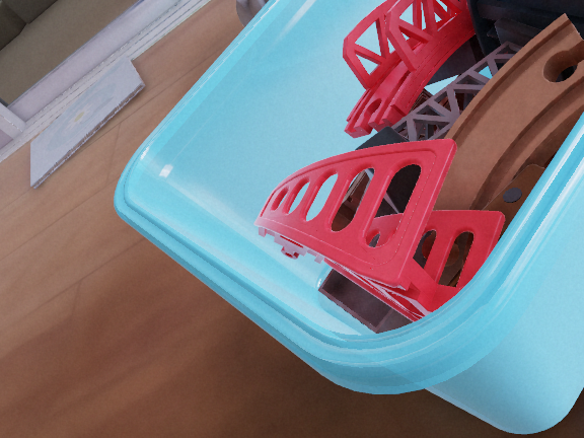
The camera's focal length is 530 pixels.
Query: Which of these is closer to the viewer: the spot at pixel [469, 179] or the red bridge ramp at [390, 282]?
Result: The red bridge ramp at [390, 282].
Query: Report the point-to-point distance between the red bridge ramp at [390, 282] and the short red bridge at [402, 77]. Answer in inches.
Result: About 6.3 inches.
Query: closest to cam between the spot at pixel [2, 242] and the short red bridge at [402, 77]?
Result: The short red bridge at [402, 77].
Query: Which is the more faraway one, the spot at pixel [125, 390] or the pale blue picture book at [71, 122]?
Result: The pale blue picture book at [71, 122].
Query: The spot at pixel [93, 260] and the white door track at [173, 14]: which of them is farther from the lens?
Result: The white door track at [173, 14].
